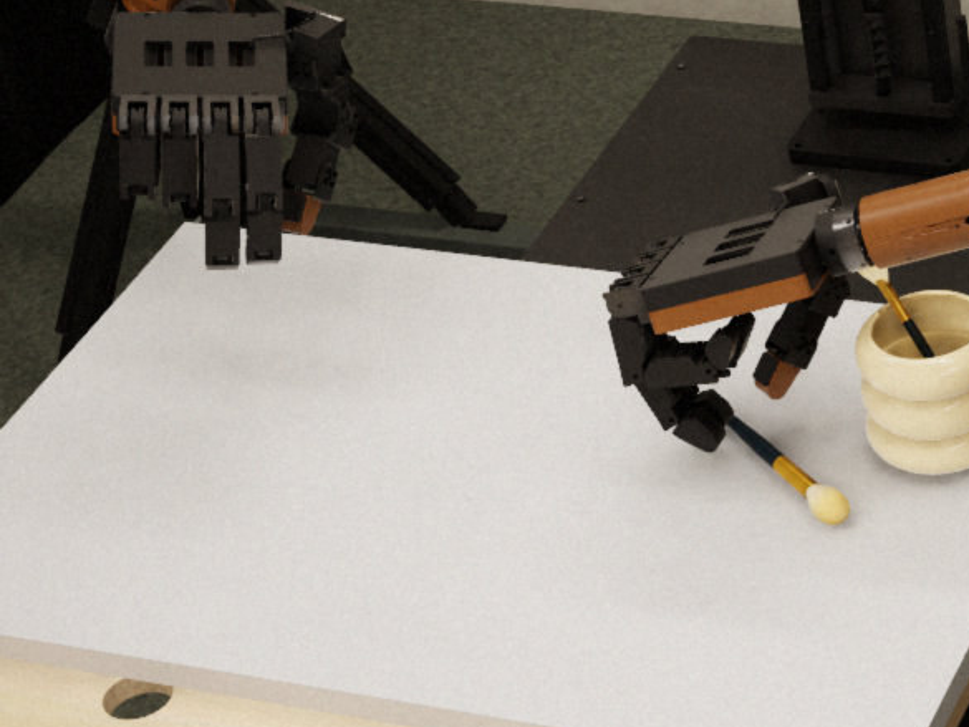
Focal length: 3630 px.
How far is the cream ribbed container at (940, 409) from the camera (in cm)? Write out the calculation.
True size ≈ 13.5 cm
Endpoints: (923, 291), (950, 473)
Size in the image = √((950 - 923)² + (473 - 291)²) = 184 px
Distance = focal length · true size / size in the image = 3630 · 13.5 / 184 = 266.3 cm
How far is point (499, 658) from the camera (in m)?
2.44
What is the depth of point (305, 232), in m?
2.70
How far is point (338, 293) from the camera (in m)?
2.83
